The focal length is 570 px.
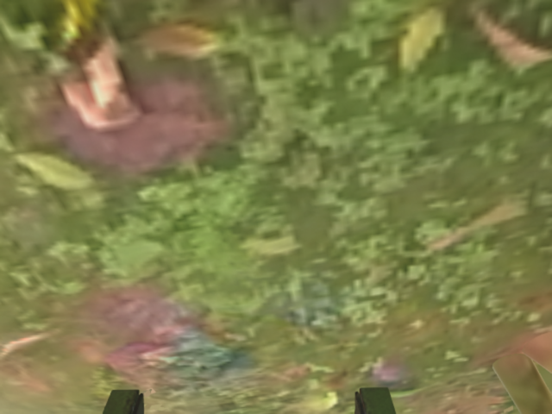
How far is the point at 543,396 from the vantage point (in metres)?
0.624

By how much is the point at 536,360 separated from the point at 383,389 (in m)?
0.580

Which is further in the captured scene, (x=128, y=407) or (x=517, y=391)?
(x=517, y=391)

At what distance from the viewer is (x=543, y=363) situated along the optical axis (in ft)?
2.073

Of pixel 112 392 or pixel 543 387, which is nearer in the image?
pixel 112 392

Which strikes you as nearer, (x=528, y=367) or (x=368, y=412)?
(x=368, y=412)

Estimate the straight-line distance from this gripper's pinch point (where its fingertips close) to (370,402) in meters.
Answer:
0.034

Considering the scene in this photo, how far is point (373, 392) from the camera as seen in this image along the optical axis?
0.144 m

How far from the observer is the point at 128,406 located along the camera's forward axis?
138 millimetres

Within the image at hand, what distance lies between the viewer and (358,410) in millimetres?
140

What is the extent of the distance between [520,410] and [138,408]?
0.612 m

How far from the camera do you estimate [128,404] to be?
0.139 m

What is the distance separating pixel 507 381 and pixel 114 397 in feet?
2.030

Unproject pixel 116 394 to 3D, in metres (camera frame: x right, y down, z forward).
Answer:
(-0.040, 0.047, 0.143)

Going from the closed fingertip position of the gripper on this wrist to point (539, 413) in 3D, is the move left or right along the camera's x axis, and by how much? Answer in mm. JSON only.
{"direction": "right", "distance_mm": 292}

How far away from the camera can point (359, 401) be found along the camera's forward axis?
0.463 feet

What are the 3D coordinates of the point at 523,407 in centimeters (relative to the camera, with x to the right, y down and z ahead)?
(27.6, 22.3, 62.9)

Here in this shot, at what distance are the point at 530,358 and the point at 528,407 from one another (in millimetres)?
60

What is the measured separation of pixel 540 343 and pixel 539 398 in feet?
0.192

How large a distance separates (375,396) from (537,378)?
588mm

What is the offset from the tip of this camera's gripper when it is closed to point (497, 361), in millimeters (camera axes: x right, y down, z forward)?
(270, 128, 521)

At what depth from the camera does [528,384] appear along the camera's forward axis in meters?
0.636

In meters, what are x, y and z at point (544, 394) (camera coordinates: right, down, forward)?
(0.297, 0.207, 0.625)

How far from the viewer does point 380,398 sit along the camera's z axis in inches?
5.57
